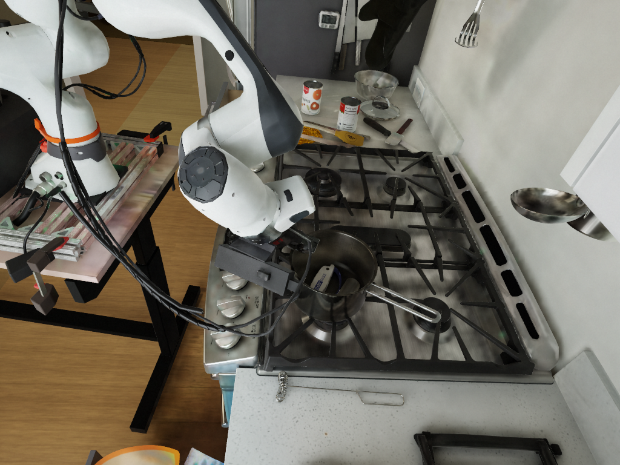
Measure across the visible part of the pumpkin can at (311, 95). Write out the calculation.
True span ≈ 13.2 cm
Endpoints: (310, 115), (313, 80)
Span in the image = √((313 - 310)² + (115 - 80)²) = 35 px
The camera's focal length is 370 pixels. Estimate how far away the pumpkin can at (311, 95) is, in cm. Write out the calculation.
Distance = focal length · true span / span in the image = 370 · 13.2 / 35 = 139.5 cm
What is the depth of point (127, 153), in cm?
115.5
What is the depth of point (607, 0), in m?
0.698
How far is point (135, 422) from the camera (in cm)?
134.6
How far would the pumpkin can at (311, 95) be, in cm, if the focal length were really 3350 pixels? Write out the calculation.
Distance = focal length · true span / span in the image = 3350 · 13.2 / 35 = 1263.4 cm
